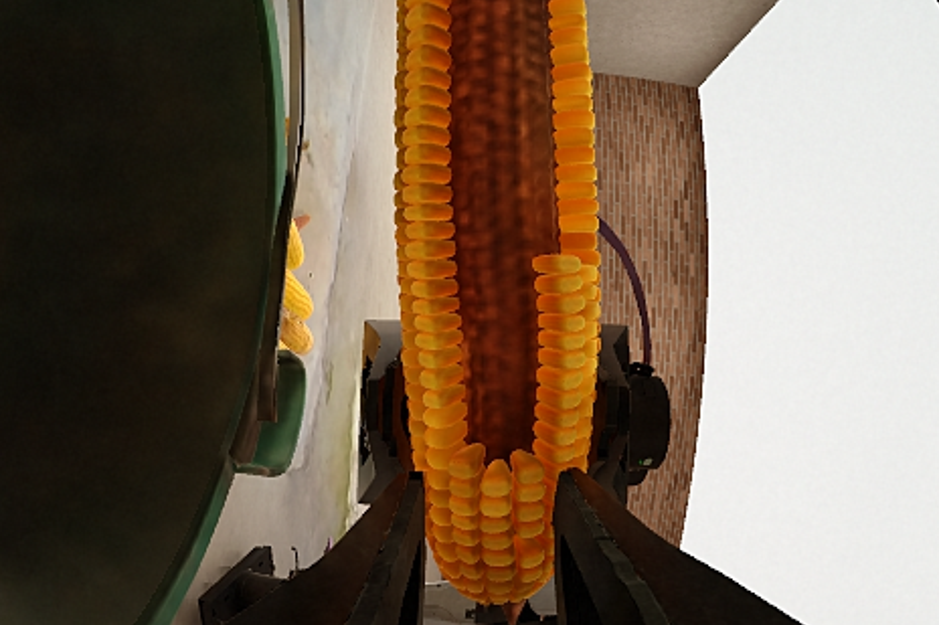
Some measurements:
Q1. Sideways and up-down adjustment to point the claw at the partly shelled corn cob at column 466, row 278? Tell me briefly.
A1. Approximately 0.2 inches to the left and 1.5 inches up.

Q2. Sideways and up-down adjustment to point the claw at the surface at column 276, row 87? Tell me briefly.
A2. Approximately 3.9 inches to the left and 3.5 inches up.

Q3. Sideways and up-down adjustment to point the claw at the surface at column 19, row 298? Tell me briefly.
A3. Approximately 10.5 inches to the left and 0.1 inches up.

